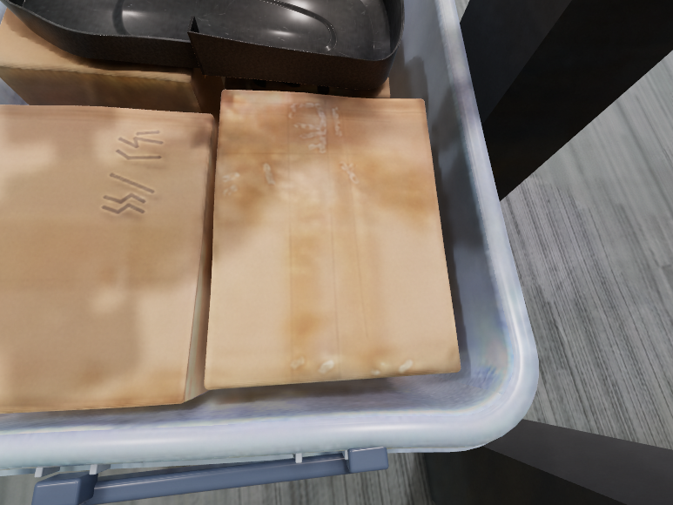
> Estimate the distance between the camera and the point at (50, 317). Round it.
The camera depth at the point at (50, 317) is 22 cm.
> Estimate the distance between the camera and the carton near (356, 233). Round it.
The camera depth at the carton near (356, 233) is 25 cm.
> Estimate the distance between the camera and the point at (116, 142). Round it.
The camera depth at the point at (116, 142) is 25 cm.
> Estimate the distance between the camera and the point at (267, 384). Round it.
The camera depth at the point at (267, 384) is 21 cm.
